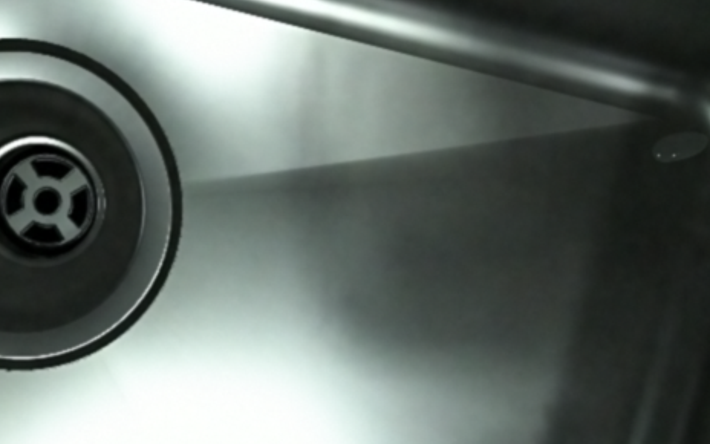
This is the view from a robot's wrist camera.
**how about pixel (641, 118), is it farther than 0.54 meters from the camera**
no

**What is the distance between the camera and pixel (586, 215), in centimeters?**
Approximately 40.8 centimeters.

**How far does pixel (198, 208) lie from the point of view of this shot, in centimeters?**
Roughly 41.0 centimeters.

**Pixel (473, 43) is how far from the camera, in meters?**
The camera is 0.401 meters from pixel (473, 43).

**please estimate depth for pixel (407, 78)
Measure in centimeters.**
Around 40.3 centimeters.

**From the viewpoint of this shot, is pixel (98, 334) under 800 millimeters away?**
yes

